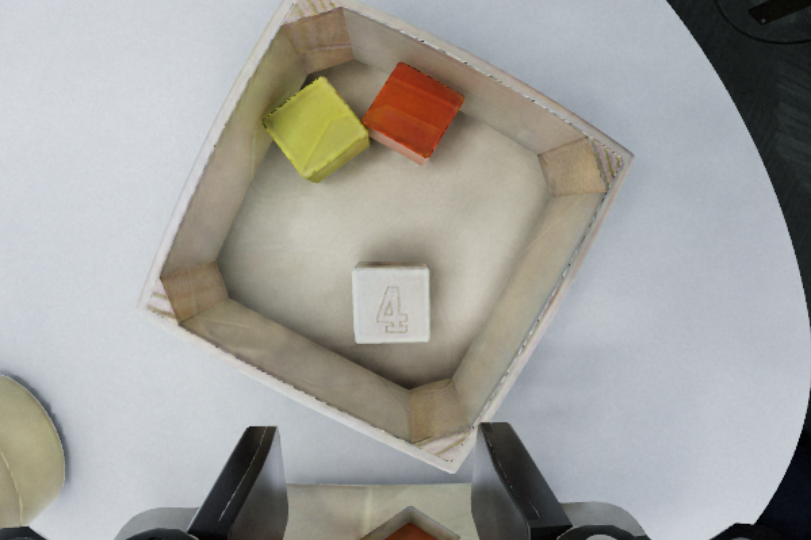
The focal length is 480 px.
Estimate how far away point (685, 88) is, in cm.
19.0
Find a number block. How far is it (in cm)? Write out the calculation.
Pixel: (381, 294)
Opposite edges: (390, 261), (391, 342)
Size in the image = √((391 - 390)² + (342 - 261)²) = 81 px
True size ≈ 3.3 cm
Depth = focal length · true size / size in the image = 480 · 3.3 / 81 = 19.6 cm
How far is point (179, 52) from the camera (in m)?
0.193
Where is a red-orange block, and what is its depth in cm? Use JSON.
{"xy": [417, 126], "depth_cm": 16.9}
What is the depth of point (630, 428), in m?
0.228
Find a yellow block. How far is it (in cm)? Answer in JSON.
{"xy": [310, 141], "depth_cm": 17.2}
